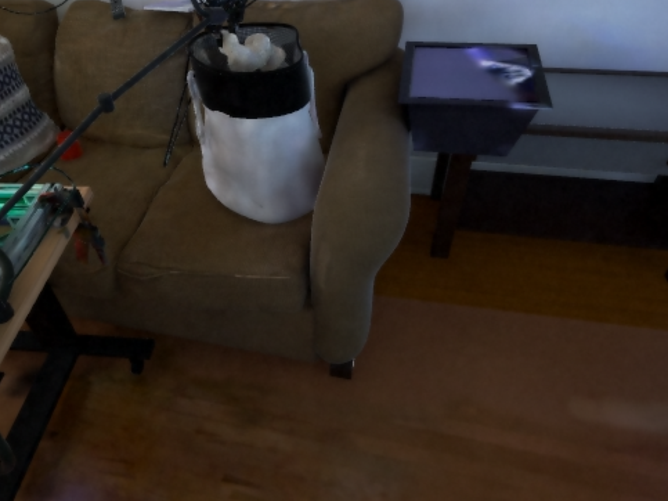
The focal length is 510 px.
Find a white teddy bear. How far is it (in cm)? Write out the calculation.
Position in the image: (249, 58)
Opposite edges: (220, 50), (284, 55)
Size in pixels = √((284 - 220)² + (55 - 50)²) = 64 px
Actual size ≈ 17.2 cm
Depth = focal length × actual size / size in pixels = 510 × 17.2 / 64 = 137.1 cm
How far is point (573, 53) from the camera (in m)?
1.76
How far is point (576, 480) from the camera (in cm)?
137.7
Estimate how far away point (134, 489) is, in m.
1.43
